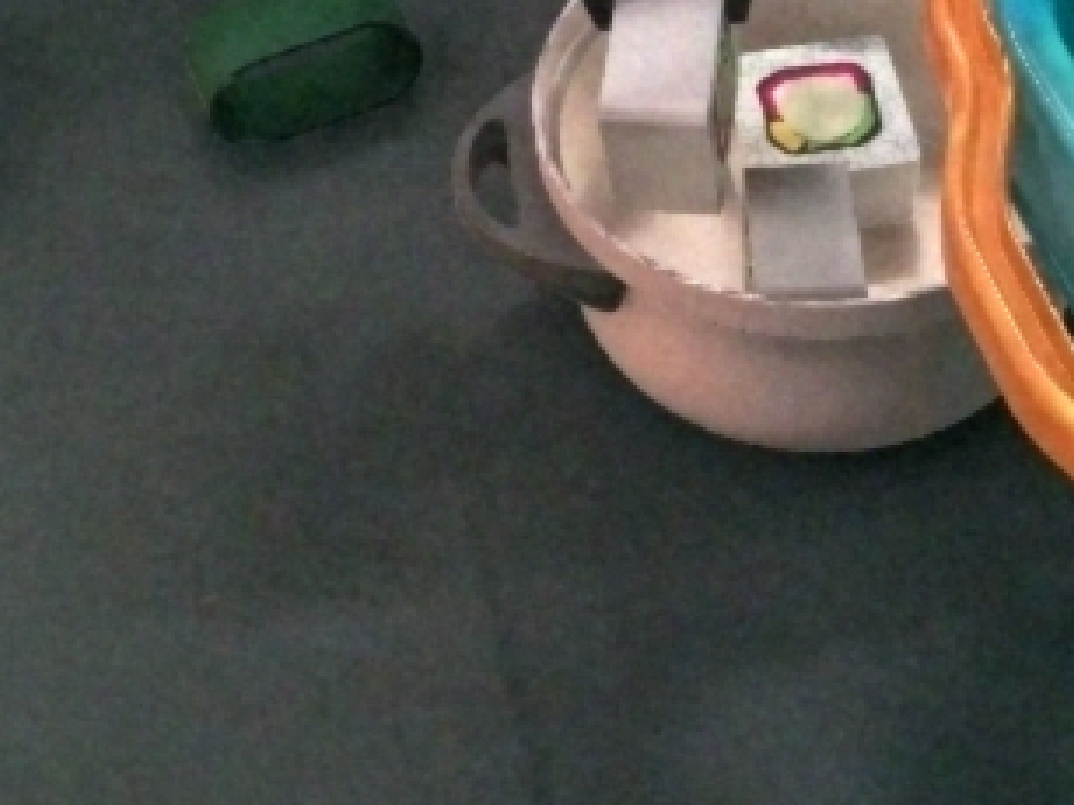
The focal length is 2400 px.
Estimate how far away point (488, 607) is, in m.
0.471
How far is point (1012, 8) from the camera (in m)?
0.385
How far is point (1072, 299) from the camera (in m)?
0.374
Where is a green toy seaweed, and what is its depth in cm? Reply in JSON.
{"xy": [334, 75], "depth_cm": 57.1}
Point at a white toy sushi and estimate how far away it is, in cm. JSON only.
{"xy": [673, 29], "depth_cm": 46.1}
